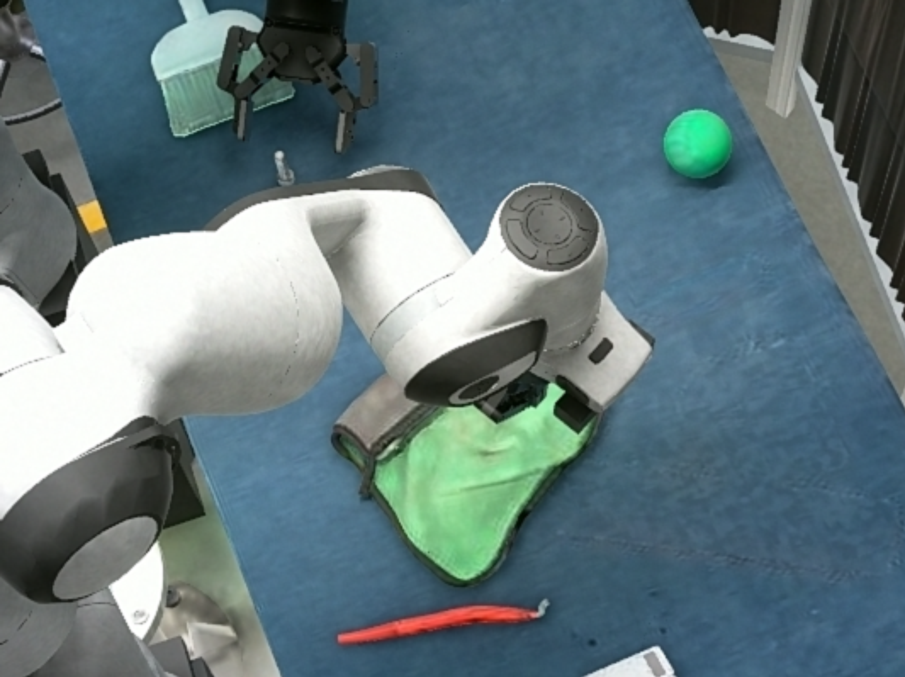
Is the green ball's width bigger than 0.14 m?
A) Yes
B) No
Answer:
B) No
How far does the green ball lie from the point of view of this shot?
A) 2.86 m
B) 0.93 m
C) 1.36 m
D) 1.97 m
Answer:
D) 1.97 m
